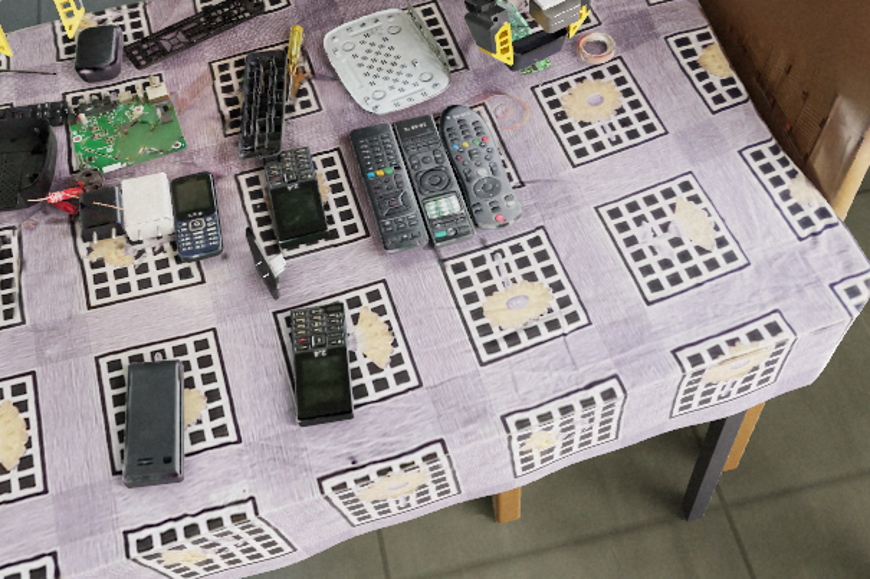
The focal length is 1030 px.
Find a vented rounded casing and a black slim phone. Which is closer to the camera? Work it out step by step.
Vented rounded casing: pixel (378, 53), depth ≈ 129.8 cm
Black slim phone: pixel (160, 397), depth ≈ 101.5 cm
Compare the depths: 101.5 < 129.8
Answer: black slim phone
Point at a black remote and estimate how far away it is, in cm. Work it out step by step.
Position in the image: (384, 173)
Edges: (368, 194), (409, 180)
Apparent size = √((409 - 368)² + (194 - 180)²) = 43 px
Physical size ≈ 4.9 cm
Depth = focal length · physical size / apparent size = 1030 · 4.9 / 43 = 117.4 cm
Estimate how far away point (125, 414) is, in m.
1.007
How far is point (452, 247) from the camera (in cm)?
112.4
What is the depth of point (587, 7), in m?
1.152
